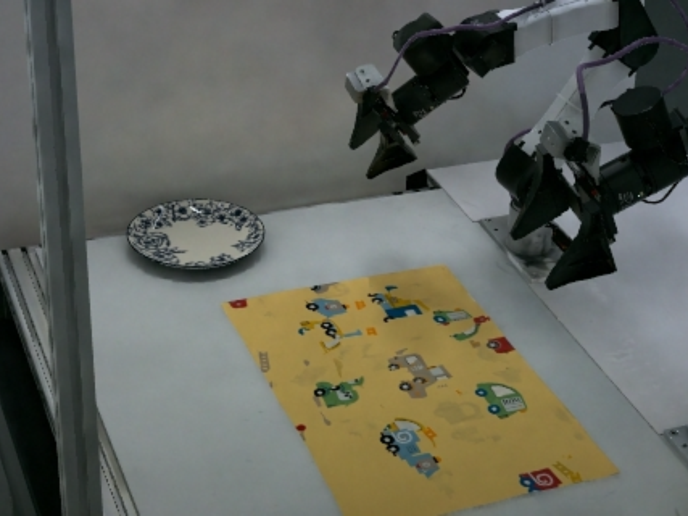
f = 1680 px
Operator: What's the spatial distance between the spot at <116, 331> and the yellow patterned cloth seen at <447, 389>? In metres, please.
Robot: Approx. 0.49 m
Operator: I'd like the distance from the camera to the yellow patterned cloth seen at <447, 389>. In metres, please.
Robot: Approx. 2.32 m
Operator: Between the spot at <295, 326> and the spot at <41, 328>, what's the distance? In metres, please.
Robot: Approx. 0.37 m
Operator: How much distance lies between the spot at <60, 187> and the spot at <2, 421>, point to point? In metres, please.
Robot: Approx. 1.12 m
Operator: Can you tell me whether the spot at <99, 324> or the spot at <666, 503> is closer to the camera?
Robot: The spot at <666, 503>
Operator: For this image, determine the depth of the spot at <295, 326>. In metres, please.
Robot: Approx. 2.45 m
